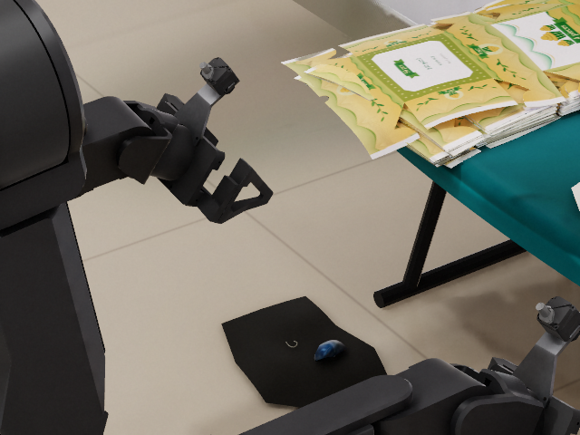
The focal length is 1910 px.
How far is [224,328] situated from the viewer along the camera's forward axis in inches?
99.50

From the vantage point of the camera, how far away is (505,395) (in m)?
1.477

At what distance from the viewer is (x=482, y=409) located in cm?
145.9

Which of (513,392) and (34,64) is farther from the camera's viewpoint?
(513,392)

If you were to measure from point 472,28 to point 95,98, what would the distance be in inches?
33.58

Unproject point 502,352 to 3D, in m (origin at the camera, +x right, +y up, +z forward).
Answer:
(0.276, -0.176, 2.483)

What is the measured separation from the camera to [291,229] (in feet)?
8.998

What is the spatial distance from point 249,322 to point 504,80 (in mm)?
493

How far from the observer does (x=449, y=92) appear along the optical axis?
7.483ft

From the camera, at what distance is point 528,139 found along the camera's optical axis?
7.384 ft

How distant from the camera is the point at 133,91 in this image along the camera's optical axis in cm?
310.3

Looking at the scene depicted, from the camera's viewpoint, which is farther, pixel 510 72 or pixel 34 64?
pixel 510 72

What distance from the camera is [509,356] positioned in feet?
8.123

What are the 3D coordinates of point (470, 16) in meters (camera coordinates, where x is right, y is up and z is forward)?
(0.234, 0.259, 2.475)

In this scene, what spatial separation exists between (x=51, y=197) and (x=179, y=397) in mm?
1236

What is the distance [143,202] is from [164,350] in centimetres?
37.4

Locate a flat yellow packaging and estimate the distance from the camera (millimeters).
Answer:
(445, 93), 2279 millimeters

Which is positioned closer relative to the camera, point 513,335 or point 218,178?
point 513,335
